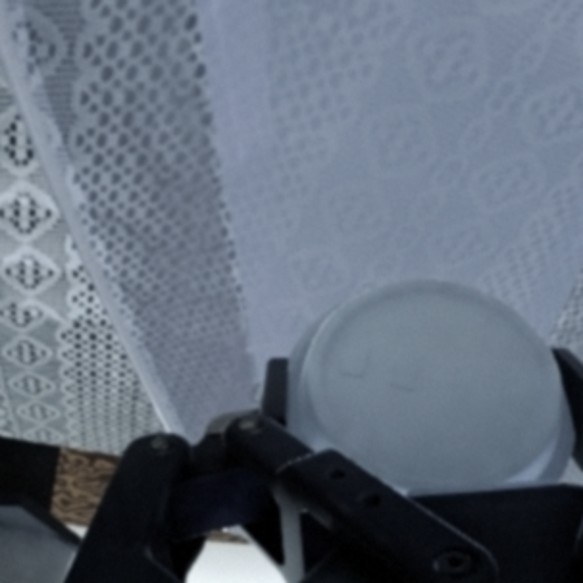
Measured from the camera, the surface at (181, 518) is 109 millimetres away.
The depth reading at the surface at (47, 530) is 412 millimetres.
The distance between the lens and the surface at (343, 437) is 128 millimetres.
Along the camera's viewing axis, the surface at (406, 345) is 145 millimetres out.
